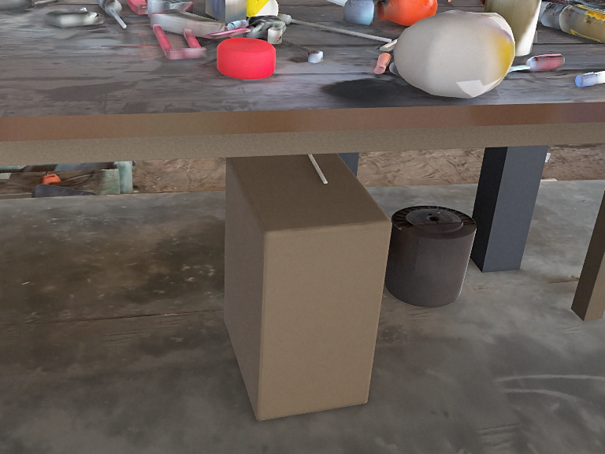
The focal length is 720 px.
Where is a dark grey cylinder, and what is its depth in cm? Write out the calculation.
Position in the image: (436, 271)
Edge pixels: (420, 306), (436, 206)
Apparent size = sqrt((436 - 420)^2 + (306 - 206)^2) = 101 px
True size ≈ 32.3 cm
Distance from the camera = focal length * true size / apparent size = 720 * 32.3 / 101 = 230.3 cm
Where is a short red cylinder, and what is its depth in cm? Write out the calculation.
Position in the image: (232, 57)
Edge pixels: (217, 58), (275, 58)
Apparent size = 275 - 217 = 58 px
True size ≈ 9.5 cm
Distance from the camera = focal length * true size / apparent size = 720 * 9.5 / 58 = 117.9 cm
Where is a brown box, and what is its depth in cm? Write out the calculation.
Position in the image: (321, 305)
Edge pixels: (308, 156), (308, 412)
Apparent size = 412 - 156 = 256 px
True size ≈ 65.2 cm
Distance from the camera = focal length * true size / apparent size = 720 * 65.2 / 256 = 183.4 cm
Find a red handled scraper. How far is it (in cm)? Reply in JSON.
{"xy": [532, 65], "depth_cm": 127.2}
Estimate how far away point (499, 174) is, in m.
2.294
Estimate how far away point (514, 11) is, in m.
1.317
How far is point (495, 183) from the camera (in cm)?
232.9
